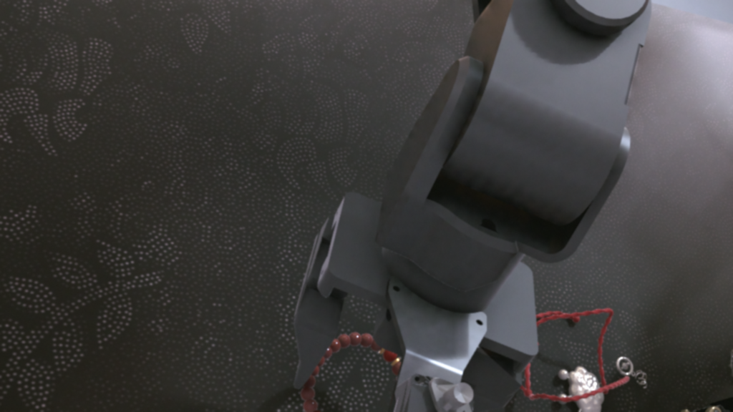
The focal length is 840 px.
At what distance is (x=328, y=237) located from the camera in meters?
0.405

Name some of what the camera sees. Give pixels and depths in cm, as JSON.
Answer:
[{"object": "red cord necklace", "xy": [584, 388], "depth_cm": 51.7}]

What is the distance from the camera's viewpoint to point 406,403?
0.304 metres

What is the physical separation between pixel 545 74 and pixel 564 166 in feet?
0.118

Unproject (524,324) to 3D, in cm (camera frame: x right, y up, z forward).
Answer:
(7.2, -5.4, 38.4)

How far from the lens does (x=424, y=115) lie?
0.361 m

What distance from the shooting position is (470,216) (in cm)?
33.9

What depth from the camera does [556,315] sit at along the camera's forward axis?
0.524 metres

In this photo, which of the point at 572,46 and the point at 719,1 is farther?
the point at 719,1

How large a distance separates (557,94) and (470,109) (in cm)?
3.4

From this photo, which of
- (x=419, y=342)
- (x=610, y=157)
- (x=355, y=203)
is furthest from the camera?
(x=355, y=203)

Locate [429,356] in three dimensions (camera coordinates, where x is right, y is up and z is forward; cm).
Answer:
(2.5, -6.1, 33.7)

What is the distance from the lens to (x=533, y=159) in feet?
1.041

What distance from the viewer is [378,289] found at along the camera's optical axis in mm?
361

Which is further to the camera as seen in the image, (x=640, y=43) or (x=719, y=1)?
(x=719, y=1)

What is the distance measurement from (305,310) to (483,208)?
9.3cm

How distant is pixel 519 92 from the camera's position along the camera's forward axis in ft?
1.033

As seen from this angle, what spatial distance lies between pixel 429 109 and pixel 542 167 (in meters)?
0.060
